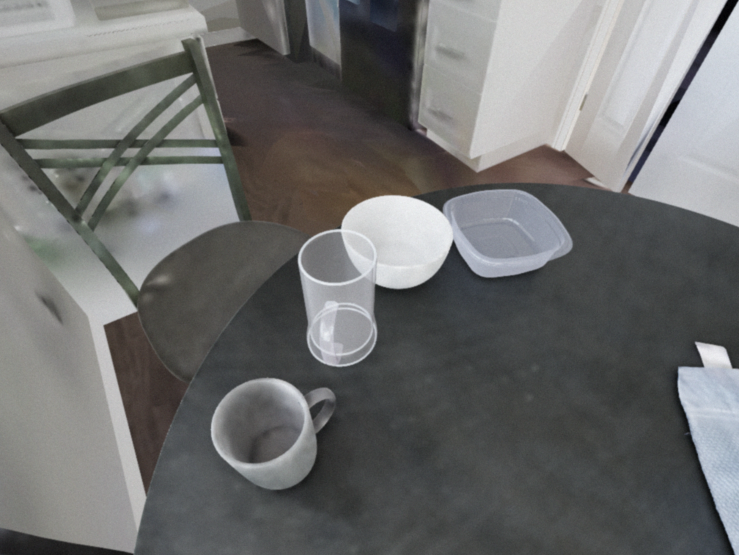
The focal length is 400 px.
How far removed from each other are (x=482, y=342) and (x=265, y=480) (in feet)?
1.058

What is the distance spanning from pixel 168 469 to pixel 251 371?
0.137 m

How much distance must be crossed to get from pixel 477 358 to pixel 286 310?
0.277 metres

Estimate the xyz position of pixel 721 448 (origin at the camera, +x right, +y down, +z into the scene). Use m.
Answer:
(0.392, 0.191, 0.448)

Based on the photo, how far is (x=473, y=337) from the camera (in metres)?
0.555

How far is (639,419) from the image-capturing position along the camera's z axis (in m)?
0.477

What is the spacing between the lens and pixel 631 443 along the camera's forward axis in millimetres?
458

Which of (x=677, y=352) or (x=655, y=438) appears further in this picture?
(x=677, y=352)

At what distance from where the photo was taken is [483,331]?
1.843 feet

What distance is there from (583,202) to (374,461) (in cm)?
61.1

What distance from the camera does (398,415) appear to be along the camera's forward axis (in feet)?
1.578

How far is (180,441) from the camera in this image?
460 mm

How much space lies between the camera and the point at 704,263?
2.136ft

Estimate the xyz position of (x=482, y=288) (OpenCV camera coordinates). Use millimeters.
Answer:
(173, 16, 616)

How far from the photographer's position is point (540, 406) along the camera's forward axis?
1.601ft

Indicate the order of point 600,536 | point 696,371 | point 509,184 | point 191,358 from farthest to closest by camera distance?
point 191,358, point 509,184, point 696,371, point 600,536

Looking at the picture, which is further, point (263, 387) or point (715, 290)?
point (715, 290)
